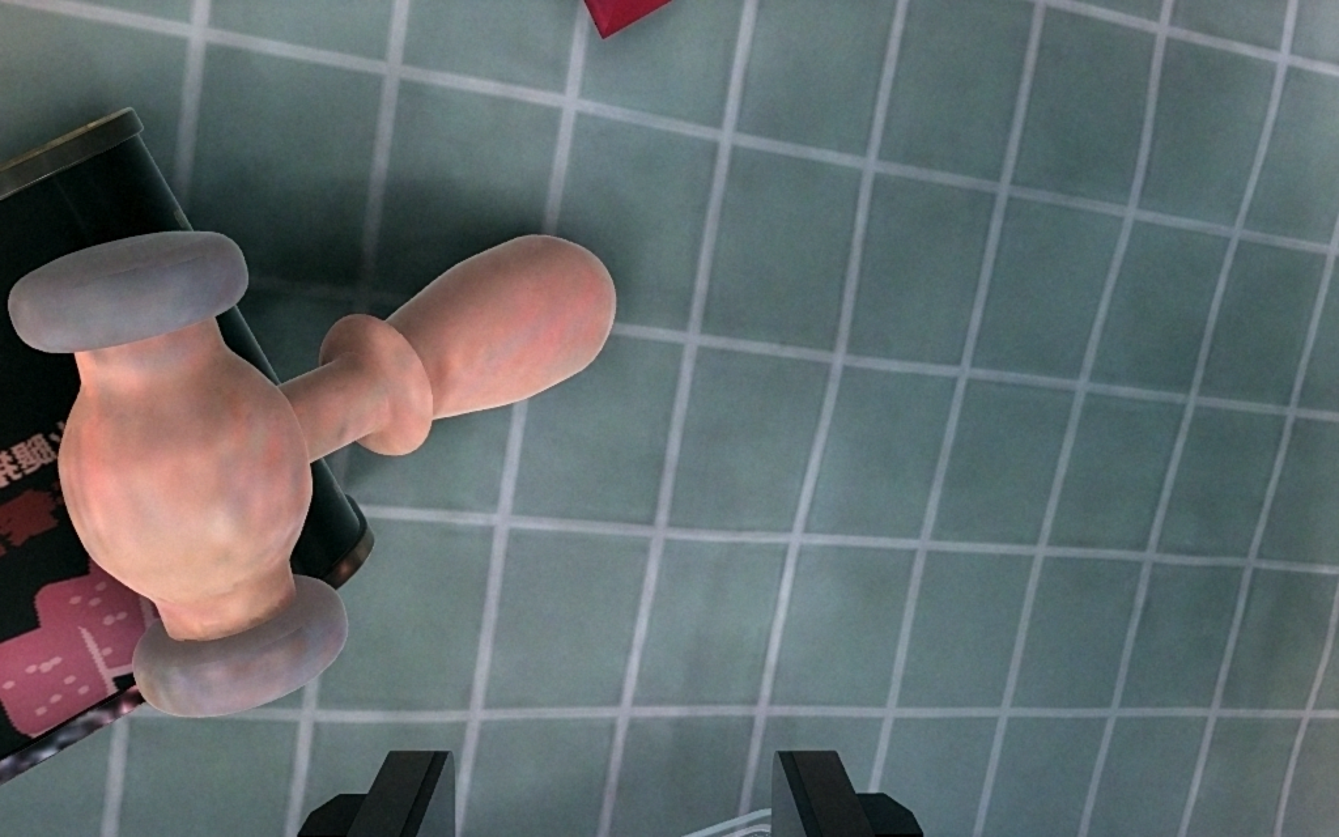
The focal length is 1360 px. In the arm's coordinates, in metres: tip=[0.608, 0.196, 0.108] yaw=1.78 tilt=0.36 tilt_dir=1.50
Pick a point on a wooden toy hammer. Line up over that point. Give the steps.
Wooden toy hammer: pixel (194, 438)
Where the gripper would land: (361, 469)
Gap right in the picture ≈ -0.038 m
Gap up in the picture ≈ 0.032 m
Picture right, in the arm's axes = (cos(yaw), sin(yaw)) = (cos(1.78), sin(1.78)) = (-0.208, 0.978)
Picture up, in the arm's axes = (-sin(yaw), cos(yaw)) = (-0.978, -0.208)
Move = gap right × picture right + gap up × picture up = -0.038 × (-0.208, 0.978) + 0.032 × (-0.978, -0.208) = (-0.023, -0.044) m
Goal = tip + move = (0.608, 0.196) + (-0.023, -0.044) = (0.585, 0.152) m
Length of the move = √((-0.023)² + (-0.044)²) = 0.050 m
Lined up already (within 0.02 m)? 0.050 ≥ 0.02, so no
